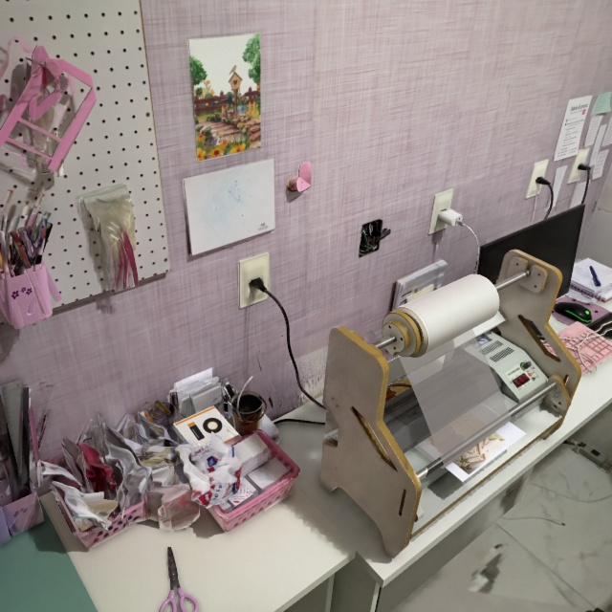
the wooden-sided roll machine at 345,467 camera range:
1.14 m.
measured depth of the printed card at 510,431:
1.18 m.
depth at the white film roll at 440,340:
1.05 m.
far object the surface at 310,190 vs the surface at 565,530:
The surface at 565,530.
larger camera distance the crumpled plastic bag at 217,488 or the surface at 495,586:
The surface at 495,586.
